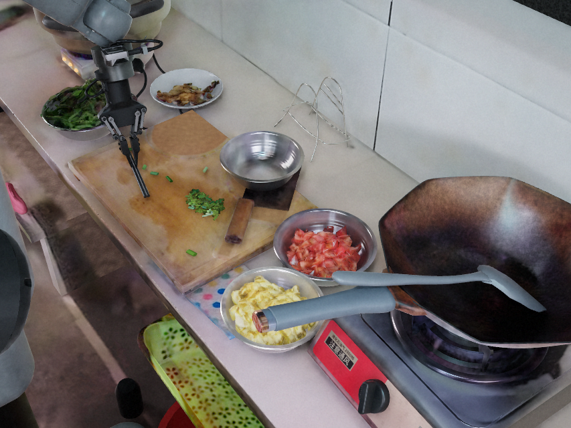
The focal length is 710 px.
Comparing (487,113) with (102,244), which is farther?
(102,244)

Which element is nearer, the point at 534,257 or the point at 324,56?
the point at 534,257

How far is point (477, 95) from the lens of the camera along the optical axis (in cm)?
125.0

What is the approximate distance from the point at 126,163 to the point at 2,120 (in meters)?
1.163

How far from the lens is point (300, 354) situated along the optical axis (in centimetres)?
114.4

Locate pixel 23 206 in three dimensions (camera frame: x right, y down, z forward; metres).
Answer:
(-0.766, -0.022, 2.044)

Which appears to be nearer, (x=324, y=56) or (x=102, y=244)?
(x=324, y=56)

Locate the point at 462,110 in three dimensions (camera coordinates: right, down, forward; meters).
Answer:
(0.322, -0.189, 1.292)

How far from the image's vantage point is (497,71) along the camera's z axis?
1.192 meters

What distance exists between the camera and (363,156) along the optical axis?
60.59 inches

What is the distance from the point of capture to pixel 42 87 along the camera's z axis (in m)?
1.724

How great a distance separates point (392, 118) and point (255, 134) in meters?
0.284

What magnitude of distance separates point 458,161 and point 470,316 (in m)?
0.417

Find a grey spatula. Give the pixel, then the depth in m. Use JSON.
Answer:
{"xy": [517, 295], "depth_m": 0.976}

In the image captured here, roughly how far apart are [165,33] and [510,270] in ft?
4.056

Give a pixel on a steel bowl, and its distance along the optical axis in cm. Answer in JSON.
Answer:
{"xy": [261, 156], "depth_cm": 146.3}

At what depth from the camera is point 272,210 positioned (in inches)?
53.30

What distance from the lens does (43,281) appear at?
7.381ft

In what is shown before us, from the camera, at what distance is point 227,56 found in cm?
184.8
